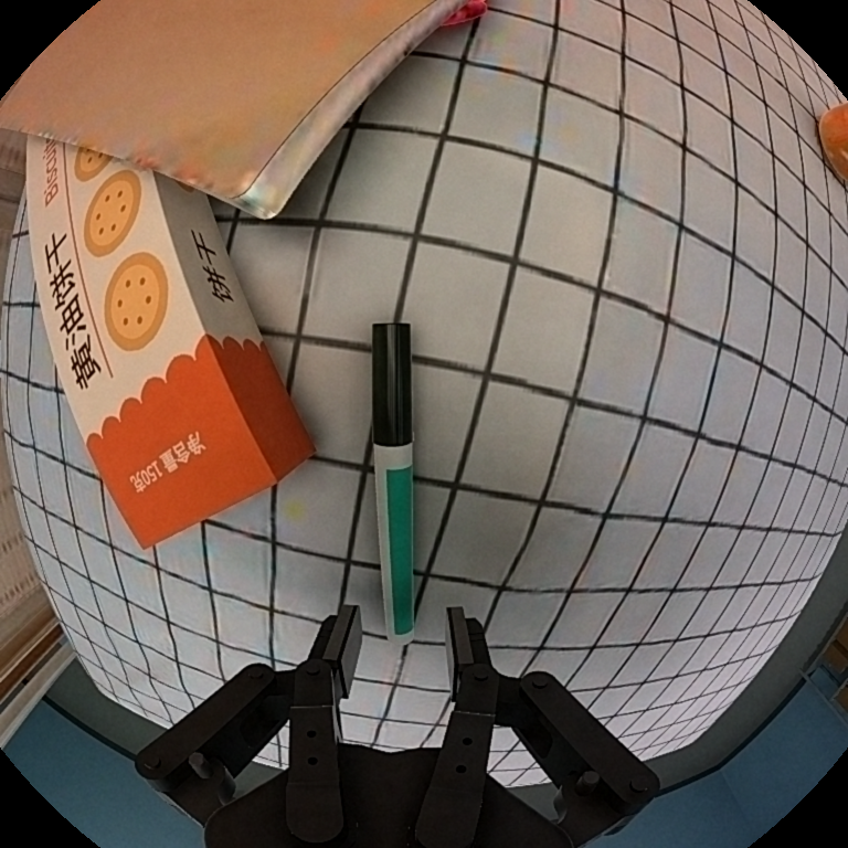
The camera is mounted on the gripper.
sideways move to the marker at (390, 463) (millimetres; count left as positive):
3
pixel (382, 449) separation from fingertips (millimetres):
77
L/R of pixel (568, 159) w.r.t. gripper:
right
